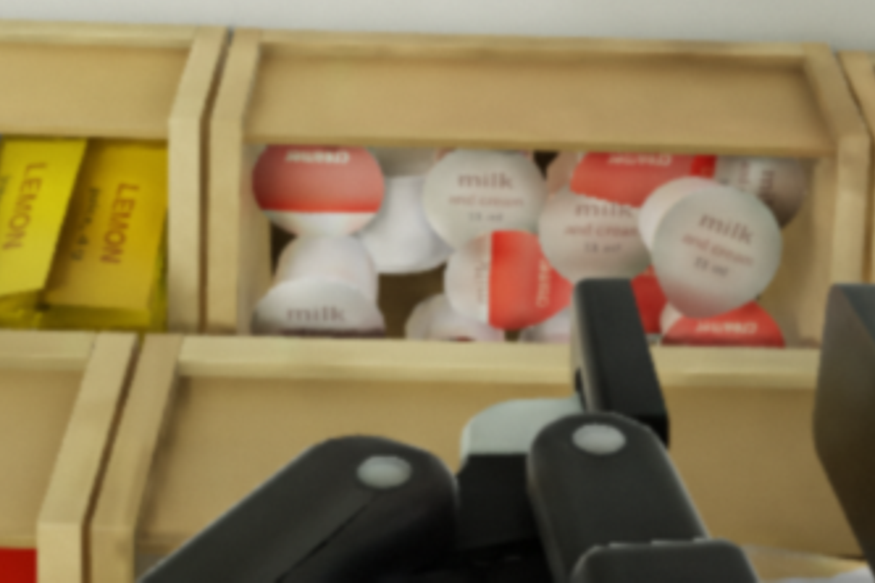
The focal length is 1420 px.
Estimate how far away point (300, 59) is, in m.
0.382
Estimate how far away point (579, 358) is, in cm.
15.0
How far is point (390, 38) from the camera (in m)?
0.386
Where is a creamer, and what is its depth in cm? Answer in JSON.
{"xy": [466, 187], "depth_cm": 37.3}
